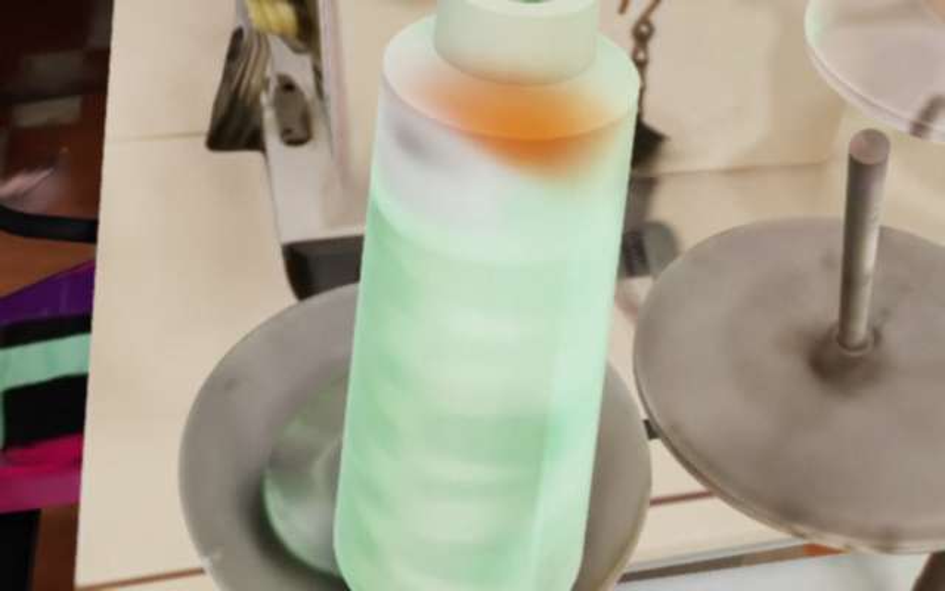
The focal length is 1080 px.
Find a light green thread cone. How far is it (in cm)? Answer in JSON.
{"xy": [448, 421], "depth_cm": 18.1}
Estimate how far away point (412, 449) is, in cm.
18.8
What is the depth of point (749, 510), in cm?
25.1
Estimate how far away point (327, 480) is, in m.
0.249
